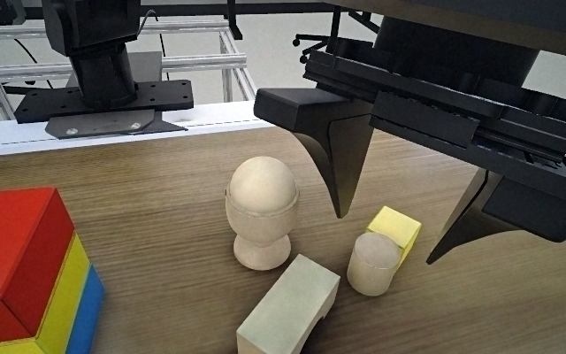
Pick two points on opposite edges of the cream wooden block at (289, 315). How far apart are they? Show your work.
Real size ≈ 3.1 cm
Edge pixels: (263, 297), (311, 330)
Size in the image = √((311 - 263)² + (330 - 297)²) = 58 px
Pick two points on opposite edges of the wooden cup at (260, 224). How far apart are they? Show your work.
Real size ≈ 4.0 cm
Edge pixels: (230, 224), (293, 226)
Size in the image = √((293 - 230)² + (226 - 224)²) = 63 px
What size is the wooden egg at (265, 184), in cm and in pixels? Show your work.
Real size ≈ 3.9 cm
Edge pixels: (231, 184), (295, 184)
Size in the image = 295 - 231 = 64 px
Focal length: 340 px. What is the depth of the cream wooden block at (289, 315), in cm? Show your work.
Distance from the camera = focal length × real size / size in the image = 340 × 3.1 / 58 = 18.2 cm
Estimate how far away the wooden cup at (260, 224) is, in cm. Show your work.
Distance from the camera = focal length × real size / size in the image = 340 × 4.0 / 63 = 21.6 cm
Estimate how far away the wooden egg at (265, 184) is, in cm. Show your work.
Distance from the camera = focal length × real size / size in the image = 340 × 3.9 / 64 = 20.7 cm
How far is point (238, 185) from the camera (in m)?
0.20
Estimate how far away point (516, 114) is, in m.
0.09
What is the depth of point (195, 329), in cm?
20.4
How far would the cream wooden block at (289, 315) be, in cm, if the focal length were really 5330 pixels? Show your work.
Distance from the camera = focal length × real size / size in the image = 5330 × 3.1 / 58 = 284.9 cm
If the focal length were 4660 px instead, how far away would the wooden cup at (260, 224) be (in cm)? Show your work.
Distance from the camera = focal length × real size / size in the image = 4660 × 4.0 / 63 = 295.9 cm
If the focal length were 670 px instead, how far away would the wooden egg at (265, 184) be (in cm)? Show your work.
Distance from the camera = focal length × real size / size in the image = 670 × 3.9 / 64 = 40.8 cm
